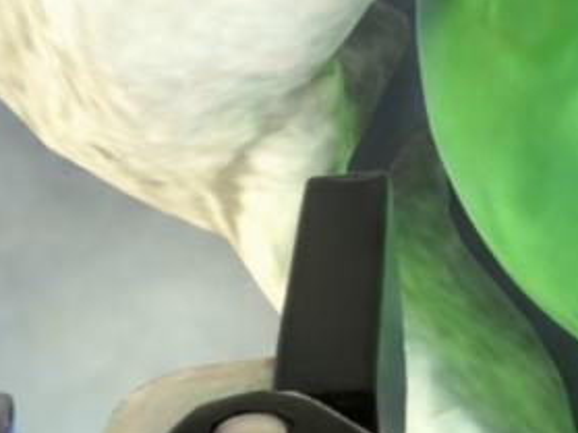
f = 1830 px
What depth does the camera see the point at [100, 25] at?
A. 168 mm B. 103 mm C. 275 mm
A

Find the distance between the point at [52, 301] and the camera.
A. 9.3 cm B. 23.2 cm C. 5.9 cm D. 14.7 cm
B

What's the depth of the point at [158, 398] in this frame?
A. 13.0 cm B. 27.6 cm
A

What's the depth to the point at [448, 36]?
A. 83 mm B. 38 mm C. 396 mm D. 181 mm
D

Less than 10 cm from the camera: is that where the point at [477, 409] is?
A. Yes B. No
B

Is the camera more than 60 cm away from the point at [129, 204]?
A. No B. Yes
A

